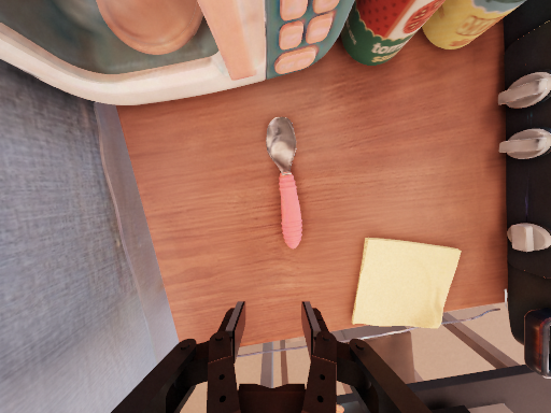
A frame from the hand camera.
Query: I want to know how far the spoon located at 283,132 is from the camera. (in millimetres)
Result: 171 millimetres
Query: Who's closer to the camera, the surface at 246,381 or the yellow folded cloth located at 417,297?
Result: the yellow folded cloth located at 417,297
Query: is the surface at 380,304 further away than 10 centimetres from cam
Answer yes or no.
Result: yes
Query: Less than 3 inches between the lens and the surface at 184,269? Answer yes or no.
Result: no
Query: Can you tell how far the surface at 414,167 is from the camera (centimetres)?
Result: 17.9 centimetres
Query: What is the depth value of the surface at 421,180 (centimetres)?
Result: 18.0 centimetres
